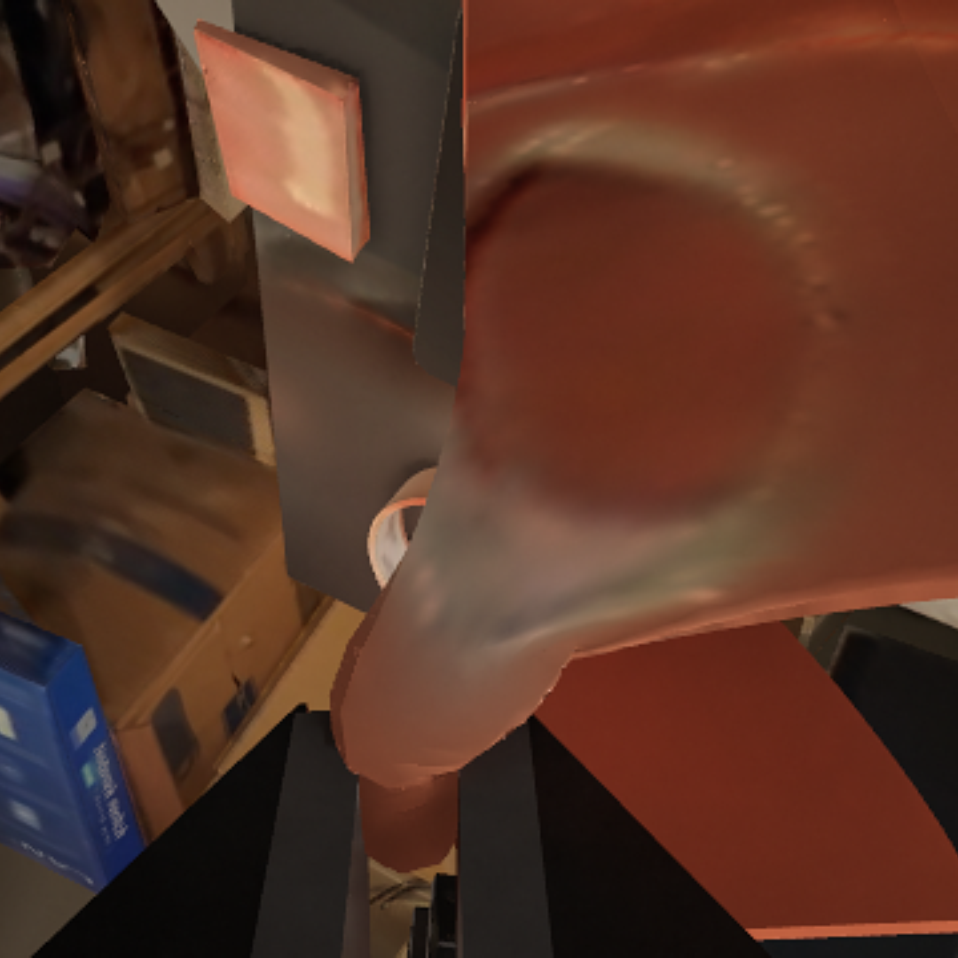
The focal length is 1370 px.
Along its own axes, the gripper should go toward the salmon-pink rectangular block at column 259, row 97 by 61 mm to the left and 16 mm up.
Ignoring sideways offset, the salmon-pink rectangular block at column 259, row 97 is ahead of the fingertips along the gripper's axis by 392 mm.
